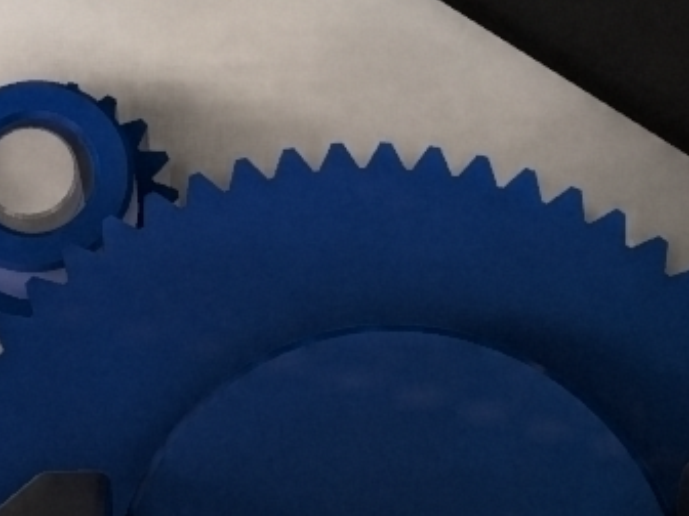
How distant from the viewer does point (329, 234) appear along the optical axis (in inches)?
4.82

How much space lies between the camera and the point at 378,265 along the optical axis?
12.2cm

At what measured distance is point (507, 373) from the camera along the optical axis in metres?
0.110

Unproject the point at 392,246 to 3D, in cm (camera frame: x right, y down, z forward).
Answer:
(0.3, -0.1, 12.3)

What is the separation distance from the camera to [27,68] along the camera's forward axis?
0.539 ft

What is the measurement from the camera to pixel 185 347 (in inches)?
4.71

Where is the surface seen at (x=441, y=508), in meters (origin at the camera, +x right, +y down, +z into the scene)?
(0.006, 0.015, 0.108)

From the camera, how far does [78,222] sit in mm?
140

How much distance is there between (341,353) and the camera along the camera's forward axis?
0.360ft

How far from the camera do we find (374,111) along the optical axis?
166 mm

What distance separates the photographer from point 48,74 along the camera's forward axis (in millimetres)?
164
